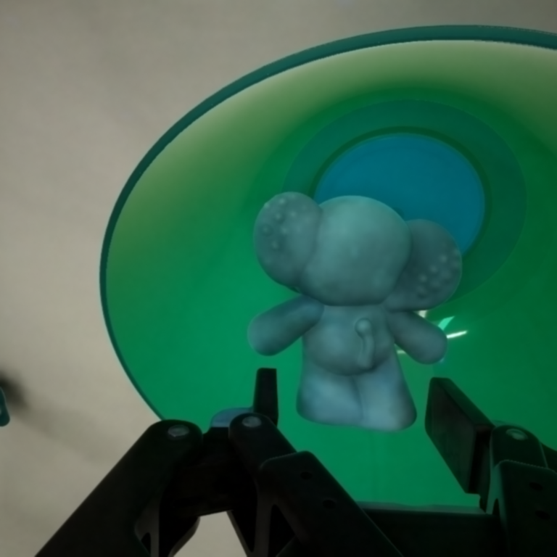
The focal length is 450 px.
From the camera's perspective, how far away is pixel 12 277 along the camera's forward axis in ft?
0.799

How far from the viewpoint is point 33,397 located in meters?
0.318

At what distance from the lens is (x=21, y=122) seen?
18.4 centimetres

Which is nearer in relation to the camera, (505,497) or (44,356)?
(505,497)

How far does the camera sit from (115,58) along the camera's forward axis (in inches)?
6.27

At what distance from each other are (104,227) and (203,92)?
84 mm

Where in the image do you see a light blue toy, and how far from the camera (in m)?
(365,279), 0.146 m

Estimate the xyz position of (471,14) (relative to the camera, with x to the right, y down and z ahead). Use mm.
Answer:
(56, -76, 129)

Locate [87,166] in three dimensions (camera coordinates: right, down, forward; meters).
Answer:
(-0.081, -0.047, 0.190)

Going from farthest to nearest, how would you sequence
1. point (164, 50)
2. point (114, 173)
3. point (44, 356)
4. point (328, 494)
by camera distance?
point (44, 356), point (114, 173), point (164, 50), point (328, 494)

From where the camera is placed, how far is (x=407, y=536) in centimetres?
8.4

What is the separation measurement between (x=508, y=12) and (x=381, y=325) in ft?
0.328

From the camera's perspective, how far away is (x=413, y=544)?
8.2 centimetres

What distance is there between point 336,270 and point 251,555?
0.083m

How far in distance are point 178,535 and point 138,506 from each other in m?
0.029

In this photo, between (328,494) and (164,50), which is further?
(164,50)

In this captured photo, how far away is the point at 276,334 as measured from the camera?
0.158 m

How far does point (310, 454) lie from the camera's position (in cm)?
9.6
